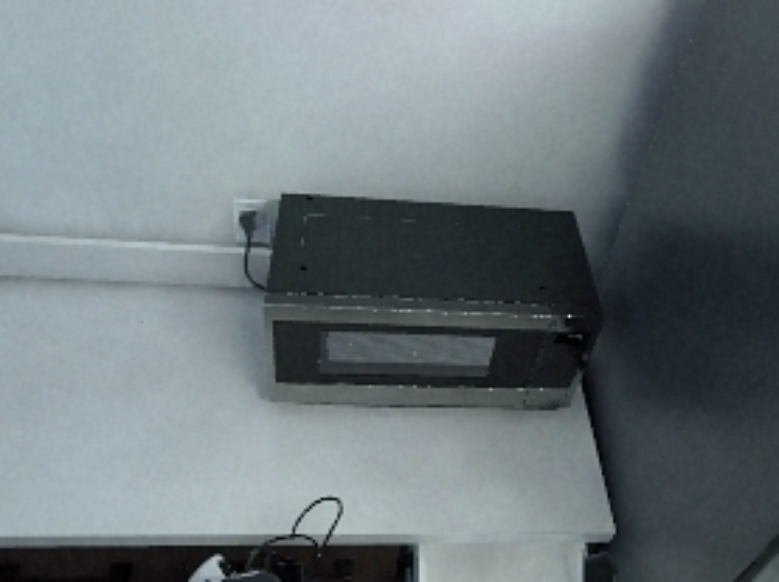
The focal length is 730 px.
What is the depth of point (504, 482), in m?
1.403
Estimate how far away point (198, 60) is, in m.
1.299
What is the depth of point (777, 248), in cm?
91.6
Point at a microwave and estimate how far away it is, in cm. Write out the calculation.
Position in the image: (527, 338)
Edges: (264, 297), (601, 310)
Size in the image = √((601 - 264)² + (310 - 297)²) = 337 px
True size ≈ 59.8 cm
Distance from the camera = focal length · true size / size in the image = 730 · 59.8 / 337 = 129.5 cm
